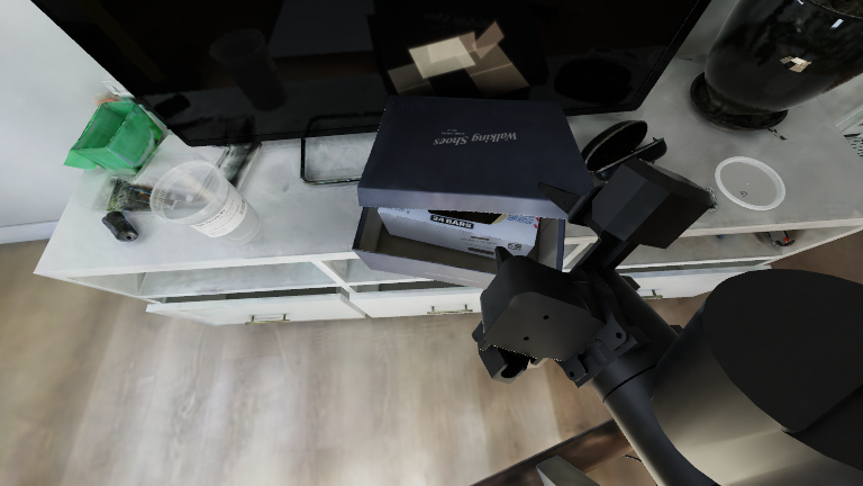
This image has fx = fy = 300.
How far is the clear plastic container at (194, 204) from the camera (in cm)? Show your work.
Physical span ≈ 11.4 cm
Opposite edges: (196, 232), (220, 171)
Span in the image = √((220 − 196)² + (232 − 171)²) = 66 px
Depth = focal length × physical span ÷ span in the image = 300 × 11.4 ÷ 66 = 51.8 cm
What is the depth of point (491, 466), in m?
0.935
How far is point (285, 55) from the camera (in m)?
0.491
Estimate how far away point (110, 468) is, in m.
0.992
